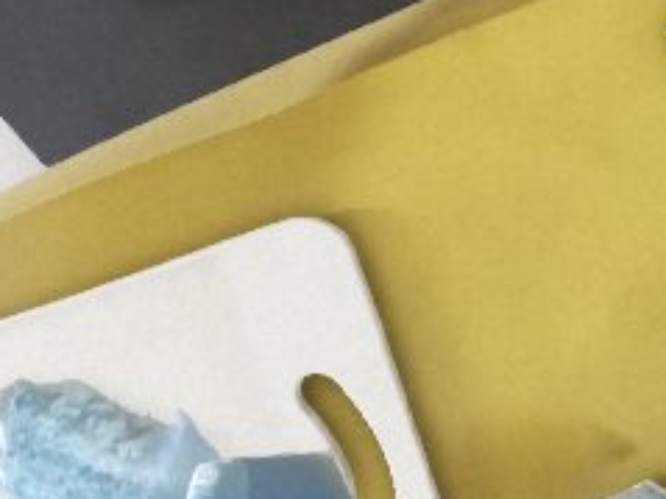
> What depth does the camera see the surface at (388, 341) at? Tell me briefly.
8.8 inches or so.
> In this picture, how far from the camera is the surface at (600, 129)? Tell me briefly.
About 7.9 inches from the camera.
> Report the depth value at the white cutting board @ (235, 361). Tell me briefly.
The white cutting board @ (235, 361) sits about 9.0 inches away.
